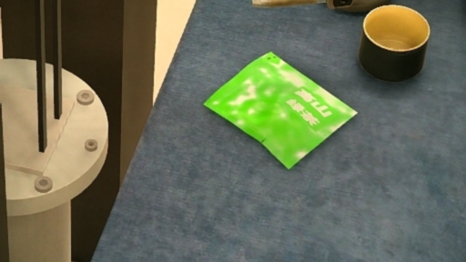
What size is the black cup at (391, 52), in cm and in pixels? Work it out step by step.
Physical size ≈ 6.8 cm
Edges: (386, 81), (400, 6)
Apparent size = √((400 - 386)² + (81 - 6)²) = 76 px
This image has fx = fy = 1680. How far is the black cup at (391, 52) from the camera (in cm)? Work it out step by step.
Distance from the camera = focal length × physical size / apparent size = 1680 × 6.8 / 76 = 150.3 cm
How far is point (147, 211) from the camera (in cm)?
132.8
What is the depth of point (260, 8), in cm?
150.1
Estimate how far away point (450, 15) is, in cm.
151.1
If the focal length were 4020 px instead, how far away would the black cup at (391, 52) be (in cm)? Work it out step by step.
Distance from the camera = focal length × physical size / apparent size = 4020 × 6.8 / 76 = 359.7 cm
